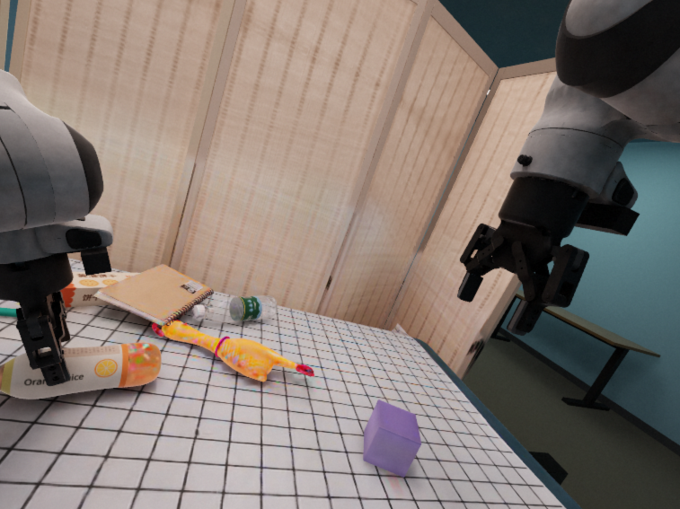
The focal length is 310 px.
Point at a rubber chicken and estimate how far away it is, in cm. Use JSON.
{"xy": [263, 357], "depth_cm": 58.2}
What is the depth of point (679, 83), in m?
0.210
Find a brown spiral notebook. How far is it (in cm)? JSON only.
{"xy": [157, 285], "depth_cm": 70.6}
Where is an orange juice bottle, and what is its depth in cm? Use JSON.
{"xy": [118, 370], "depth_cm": 44.4}
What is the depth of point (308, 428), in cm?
52.9
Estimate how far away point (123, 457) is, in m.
0.380
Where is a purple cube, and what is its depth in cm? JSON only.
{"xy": [398, 439], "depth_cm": 48.6}
